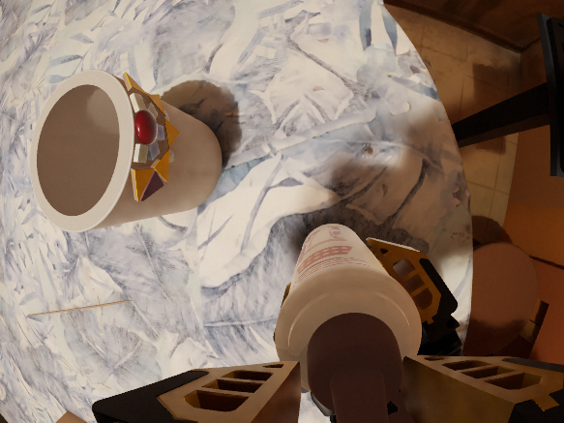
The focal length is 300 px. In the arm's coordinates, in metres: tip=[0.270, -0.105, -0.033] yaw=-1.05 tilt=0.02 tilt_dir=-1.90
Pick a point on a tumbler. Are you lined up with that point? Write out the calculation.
Tumbler: at (126, 175)
Spot straight below the gripper: (350, 366)
Gap right in the picture ≈ -0.110 m
Gap up in the picture ≈ 0.072 m
Picture right, in the arm's axes = (cos(yaw), sin(yaw)) = (cos(-1.05), sin(-1.05)) = (0.498, -0.867)
Picture up, in the arm's axes = (-sin(yaw), cos(yaw)) = (0.867, 0.498)
Move = gap right × picture right + gap up × picture up = -0.110 × (0.498, -0.867) + 0.072 × (0.867, 0.498) = (0.008, 0.131) m
Target = tip + move = (0.270, -0.105) + (0.008, 0.131) = (0.278, 0.026) m
Length of the move = √(0.008² + 0.131²) = 0.131 m
Lined up (within 0.02 m)? 0.131 ≥ 0.02, so no
